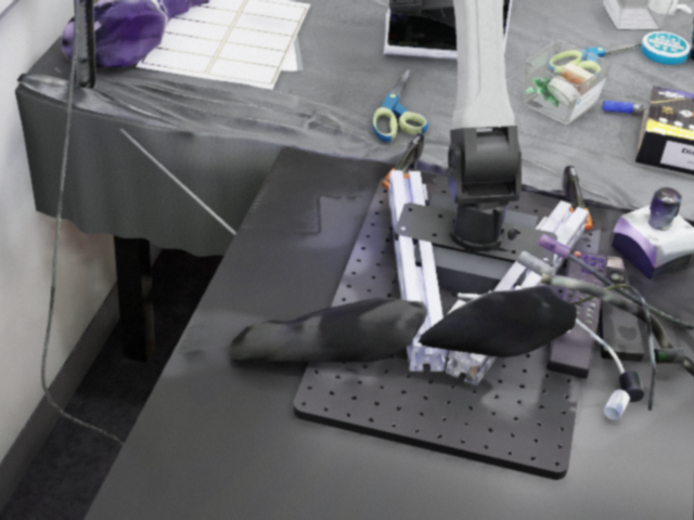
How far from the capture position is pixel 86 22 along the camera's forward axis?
165.7cm

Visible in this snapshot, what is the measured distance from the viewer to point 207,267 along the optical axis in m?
2.538

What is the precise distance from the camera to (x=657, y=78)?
1876mm

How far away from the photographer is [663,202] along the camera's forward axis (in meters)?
1.451

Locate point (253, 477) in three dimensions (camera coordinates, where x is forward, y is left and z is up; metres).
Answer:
(1.205, 0.098, -0.226)

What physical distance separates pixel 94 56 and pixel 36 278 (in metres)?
0.443

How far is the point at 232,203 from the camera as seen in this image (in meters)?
1.761

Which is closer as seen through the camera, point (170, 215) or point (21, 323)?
point (170, 215)

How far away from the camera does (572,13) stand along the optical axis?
202.9 centimetres

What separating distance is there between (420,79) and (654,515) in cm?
85.7

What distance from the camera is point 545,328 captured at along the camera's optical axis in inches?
49.79

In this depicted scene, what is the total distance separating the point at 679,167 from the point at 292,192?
569mm

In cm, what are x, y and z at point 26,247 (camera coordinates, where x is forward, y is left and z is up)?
(189.4, 52.4, 2.0)

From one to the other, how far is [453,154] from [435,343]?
247 mm

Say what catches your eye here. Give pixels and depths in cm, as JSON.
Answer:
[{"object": "white purple block", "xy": [648, 238], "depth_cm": 146.6}, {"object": "white label sheets", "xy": [235, 47], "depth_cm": 185.1}, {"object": "clear plastic box", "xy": [562, 92], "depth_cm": 172.0}]

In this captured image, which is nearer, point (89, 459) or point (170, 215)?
point (170, 215)

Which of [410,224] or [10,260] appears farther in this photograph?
[10,260]

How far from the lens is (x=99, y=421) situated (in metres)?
2.183
